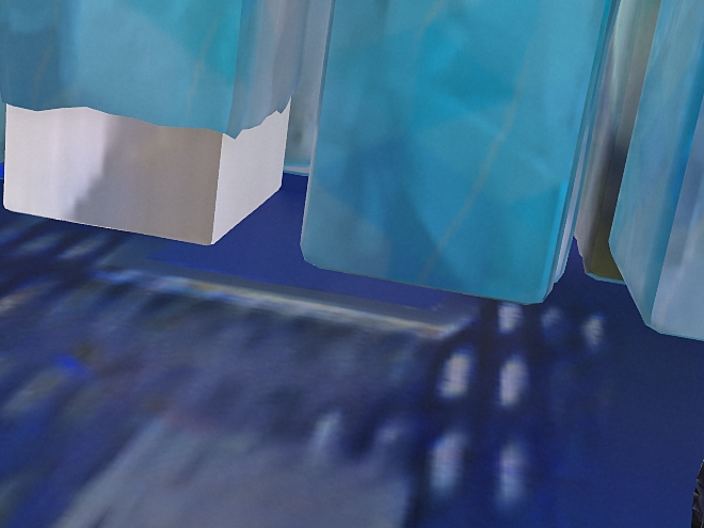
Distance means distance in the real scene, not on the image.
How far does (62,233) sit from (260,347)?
0.410 ft

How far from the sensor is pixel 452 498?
24.8 cm

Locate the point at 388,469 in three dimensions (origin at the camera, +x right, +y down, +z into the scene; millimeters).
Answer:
(10, 55, 256)

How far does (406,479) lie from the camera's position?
25.3 cm

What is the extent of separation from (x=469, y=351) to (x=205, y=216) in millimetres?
118

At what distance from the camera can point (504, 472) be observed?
26.3 cm

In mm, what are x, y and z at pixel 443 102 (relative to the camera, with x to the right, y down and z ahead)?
(23, -40, 237)

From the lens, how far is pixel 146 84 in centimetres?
24.8

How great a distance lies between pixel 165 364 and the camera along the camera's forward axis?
29.8 cm

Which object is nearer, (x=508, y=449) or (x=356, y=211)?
(x=356, y=211)

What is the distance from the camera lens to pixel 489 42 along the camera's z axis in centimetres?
23.2

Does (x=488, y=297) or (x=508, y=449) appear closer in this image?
(x=488, y=297)

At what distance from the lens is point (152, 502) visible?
0.756 feet

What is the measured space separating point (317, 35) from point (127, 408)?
5.60 inches

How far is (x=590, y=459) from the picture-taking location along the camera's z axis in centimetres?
27.7

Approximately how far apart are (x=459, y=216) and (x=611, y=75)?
135 mm

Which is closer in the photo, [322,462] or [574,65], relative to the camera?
[574,65]
